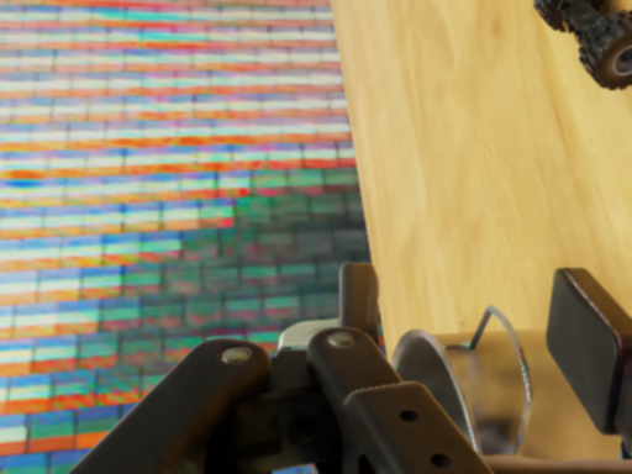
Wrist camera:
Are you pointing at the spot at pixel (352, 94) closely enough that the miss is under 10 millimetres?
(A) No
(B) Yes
(A)

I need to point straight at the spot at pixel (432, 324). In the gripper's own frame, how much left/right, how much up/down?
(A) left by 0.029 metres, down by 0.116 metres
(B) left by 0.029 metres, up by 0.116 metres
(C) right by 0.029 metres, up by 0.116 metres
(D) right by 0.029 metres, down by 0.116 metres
(D)

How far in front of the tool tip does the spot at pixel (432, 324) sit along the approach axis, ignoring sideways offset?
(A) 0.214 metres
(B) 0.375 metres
(A)

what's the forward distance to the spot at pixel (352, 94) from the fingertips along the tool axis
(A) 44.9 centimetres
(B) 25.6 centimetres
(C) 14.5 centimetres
(A)

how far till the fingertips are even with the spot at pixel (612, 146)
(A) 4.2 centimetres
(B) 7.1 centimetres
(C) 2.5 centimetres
(B)

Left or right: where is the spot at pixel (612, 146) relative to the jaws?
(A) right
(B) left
(A)

